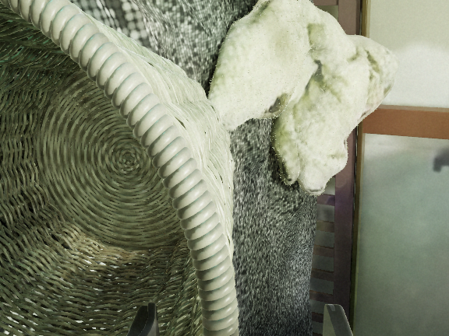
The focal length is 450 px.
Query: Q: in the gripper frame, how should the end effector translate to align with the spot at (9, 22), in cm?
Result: left: 14 centimetres, up: 12 centimetres
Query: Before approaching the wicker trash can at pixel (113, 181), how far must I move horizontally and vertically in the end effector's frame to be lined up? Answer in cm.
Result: left: 12 centimetres, down: 2 centimetres
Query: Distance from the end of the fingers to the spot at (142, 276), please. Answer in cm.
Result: 24 centimetres
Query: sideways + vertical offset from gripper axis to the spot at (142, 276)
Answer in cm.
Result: left: 9 centimetres, down: 9 centimetres
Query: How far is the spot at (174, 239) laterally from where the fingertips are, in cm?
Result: left: 7 centimetres
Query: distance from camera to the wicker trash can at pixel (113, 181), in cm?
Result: 42 centimetres
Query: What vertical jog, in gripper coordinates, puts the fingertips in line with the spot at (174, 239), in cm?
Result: down: 8 centimetres
